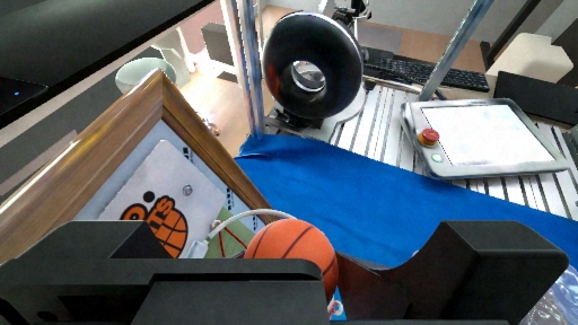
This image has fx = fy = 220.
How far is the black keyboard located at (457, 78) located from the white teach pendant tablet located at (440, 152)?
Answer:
It's about 41.0 centimetres.
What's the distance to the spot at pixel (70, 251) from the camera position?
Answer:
Somewhere near 4.2 centimetres.
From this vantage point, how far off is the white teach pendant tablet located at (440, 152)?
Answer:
Looks like 50.9 centimetres.
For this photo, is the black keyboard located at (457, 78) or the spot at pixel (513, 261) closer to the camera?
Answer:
That's the spot at pixel (513, 261).
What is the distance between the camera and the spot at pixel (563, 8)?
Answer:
102.6 centimetres.
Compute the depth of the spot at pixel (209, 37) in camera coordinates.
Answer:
167.3 centimetres.
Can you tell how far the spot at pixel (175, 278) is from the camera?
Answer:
The depth is 3.7 centimetres.
